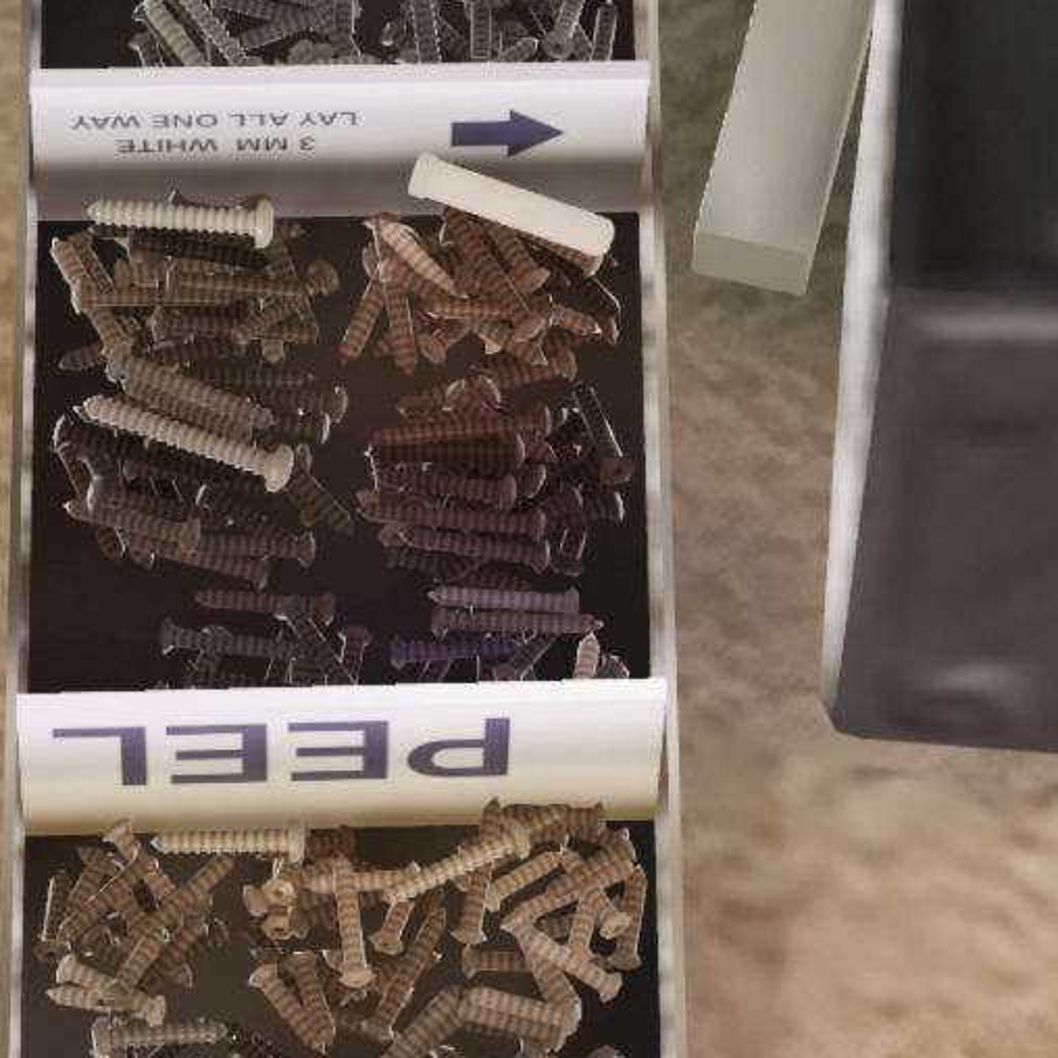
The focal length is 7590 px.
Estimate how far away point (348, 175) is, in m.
1.199
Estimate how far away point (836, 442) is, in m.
1.181
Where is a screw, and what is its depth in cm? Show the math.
Location: (117, 1038)
Endpoints: (92, 1038), (218, 1038)
Apparent span = 218 - 92 = 126 px
Physical span ≈ 1.9 cm
Depth = focal length × physical span / apparent span = 7590 × 1.9 / 126 = 114.5 cm
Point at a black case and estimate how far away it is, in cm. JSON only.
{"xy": [1019, 417], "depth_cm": 107.9}
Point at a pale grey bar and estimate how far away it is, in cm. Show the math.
Location: (813, 3)
Endpoints: (729, 102), (845, 131)
Apparent span = √((845 - 729)² + (131 - 102)²) = 120 px
Physical span ≈ 1.9 cm
Depth = focal length × physical span / apparent span = 7590 × 1.9 / 120 = 120.2 cm
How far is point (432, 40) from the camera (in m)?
1.206
